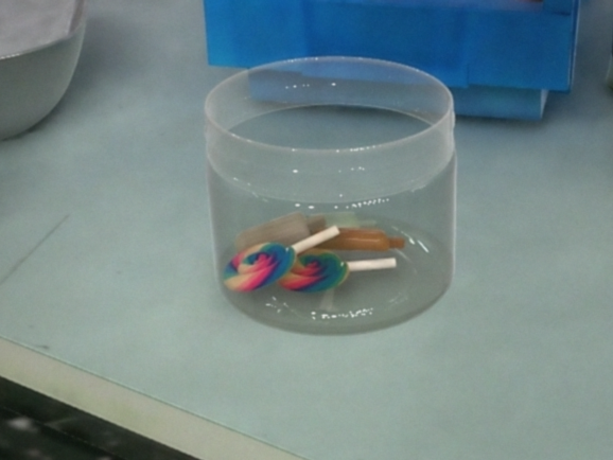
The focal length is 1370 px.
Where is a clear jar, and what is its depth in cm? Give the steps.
Location: (327, 169)
Endpoints: (207, 202), (455, 190)
Apparent size = sqrt((455 - 207)**2 + (202 - 190)**2) = 248 px
Physical size ~ 7.8 cm
Depth = focal length * physical size / apparent size = 1370 * 7.8 / 248 = 43.1 cm
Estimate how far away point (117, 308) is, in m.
0.454
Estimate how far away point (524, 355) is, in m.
0.433
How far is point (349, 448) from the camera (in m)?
0.390
